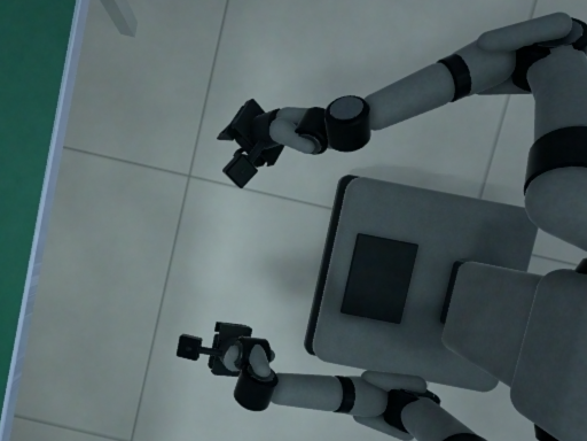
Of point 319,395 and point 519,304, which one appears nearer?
point 519,304

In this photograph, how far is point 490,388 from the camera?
4.239 ft

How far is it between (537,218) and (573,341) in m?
0.144

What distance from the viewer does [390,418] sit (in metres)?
0.865

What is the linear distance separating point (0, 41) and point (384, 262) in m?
0.924

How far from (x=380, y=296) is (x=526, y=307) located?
508mm

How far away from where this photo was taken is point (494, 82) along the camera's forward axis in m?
0.778

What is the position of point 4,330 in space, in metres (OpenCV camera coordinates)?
(-0.399, 0.151, 0.621)

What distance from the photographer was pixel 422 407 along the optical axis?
0.825m

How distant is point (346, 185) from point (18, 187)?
0.858 metres

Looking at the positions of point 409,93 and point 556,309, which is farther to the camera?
point 409,93

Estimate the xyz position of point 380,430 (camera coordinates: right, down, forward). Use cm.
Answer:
(14.9, 37.2, 88.0)

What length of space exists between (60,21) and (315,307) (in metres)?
0.923

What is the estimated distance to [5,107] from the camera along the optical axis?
61.9cm

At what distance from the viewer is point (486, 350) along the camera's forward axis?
81.8 cm

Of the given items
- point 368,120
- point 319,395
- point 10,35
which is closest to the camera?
point 10,35

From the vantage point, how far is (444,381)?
50.39 inches

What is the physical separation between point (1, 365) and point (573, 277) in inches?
29.20

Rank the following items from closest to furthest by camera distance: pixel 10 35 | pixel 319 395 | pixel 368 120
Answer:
pixel 10 35 → pixel 368 120 → pixel 319 395

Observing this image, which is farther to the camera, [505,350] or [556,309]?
[505,350]

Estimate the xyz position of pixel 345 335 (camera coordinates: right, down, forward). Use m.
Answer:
(0.123, 0.289, 1.237)

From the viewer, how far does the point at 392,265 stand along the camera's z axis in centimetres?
124.2

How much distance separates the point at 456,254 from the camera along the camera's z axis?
49.94 inches
